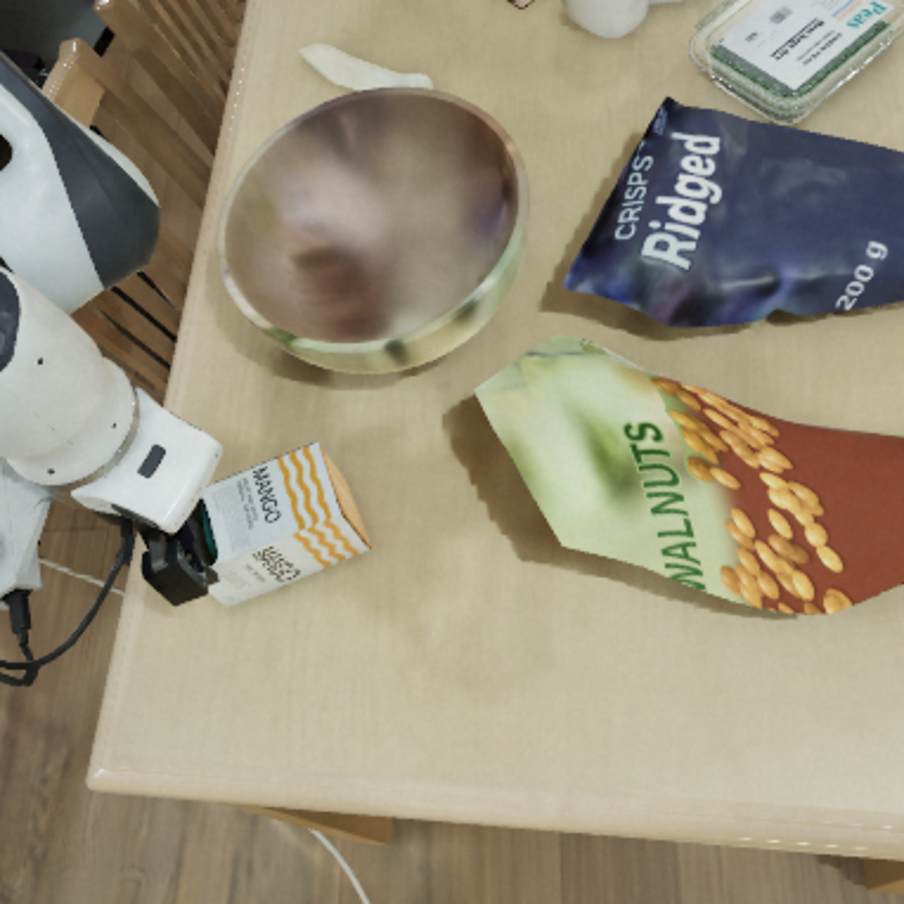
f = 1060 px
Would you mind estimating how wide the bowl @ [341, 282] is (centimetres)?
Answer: about 27.7 cm
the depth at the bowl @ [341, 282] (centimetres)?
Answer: about 102.5 cm
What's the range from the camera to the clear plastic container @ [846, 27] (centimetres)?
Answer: about 97.0 cm
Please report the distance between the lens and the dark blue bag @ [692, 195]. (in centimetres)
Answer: about 87.3 cm
